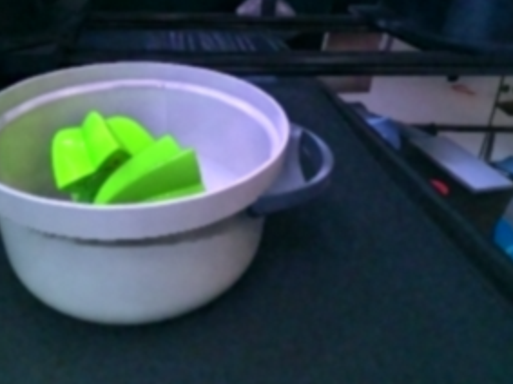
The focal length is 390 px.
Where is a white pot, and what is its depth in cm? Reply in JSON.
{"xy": [98, 270], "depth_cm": 11.6}
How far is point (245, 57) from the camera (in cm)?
35.9
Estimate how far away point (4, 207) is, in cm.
10.7
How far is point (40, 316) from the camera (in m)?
0.140
